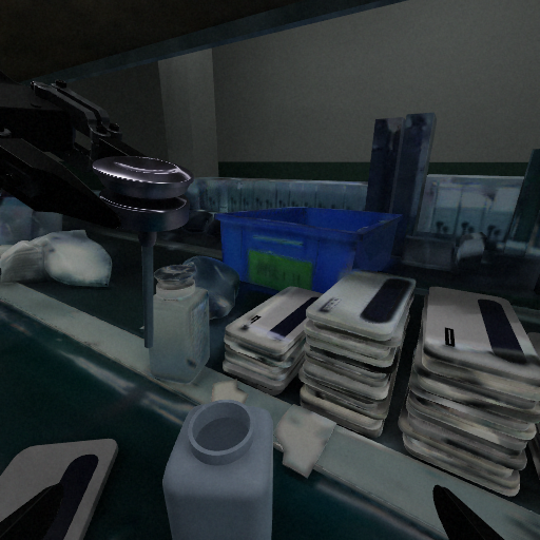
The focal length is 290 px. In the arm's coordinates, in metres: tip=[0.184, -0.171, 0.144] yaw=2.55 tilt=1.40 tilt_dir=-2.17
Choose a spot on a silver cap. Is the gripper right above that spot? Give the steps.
Silver cap: at (128, 182)
Spot straight below the gripper: below the image
Error right in the image ~ -0.051 m
Error up in the image ~ 0.068 m
Image right, in the arm's axes = (cos(yaw), sin(yaw)) = (cos(2.55), sin(2.55)) = (-0.830, 0.558)
Image up, in the arm's axes = (-sin(yaw), cos(yaw)) = (-0.558, -0.830)
Move = error right * image right + error up * image up = -0.051 * (-0.830, 0.558) + 0.068 * (-0.558, -0.830) = (0.004, -0.085) m
Target = tip + move = (0.184, -0.171) + (0.004, -0.085) = (0.188, -0.256) m
Distance to move = sqrt(0.004**2 + (-0.085)**2) = 0.085 m
Lined up (within 0.02 m)? 0.085 >= 0.02, so no
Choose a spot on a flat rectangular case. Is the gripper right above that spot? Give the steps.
Flat rectangular case: at (316, 372)
Spot straight below the gripper: below the image
Error right in the image ~ 0.051 m
Error up in the image ~ 0.172 m
Image right, in the arm's axes = (cos(yaw), sin(yaw)) = (cos(2.55), sin(2.55)) = (-0.830, 0.558)
Image up, in the arm's axes = (-sin(yaw), cos(yaw)) = (-0.558, -0.830)
Move = error right * image right + error up * image up = 0.051 * (-0.830, 0.558) + 0.172 * (-0.558, -0.830) = (-0.138, -0.114) m
Target = tip + move = (0.184, -0.171) + (-0.138, -0.114) = (0.046, -0.285) m
Distance to move = sqrt((-0.138)**2 + (-0.114)**2) = 0.179 m
Lined up (within 0.02 m)? 0.179 >= 0.02, so no
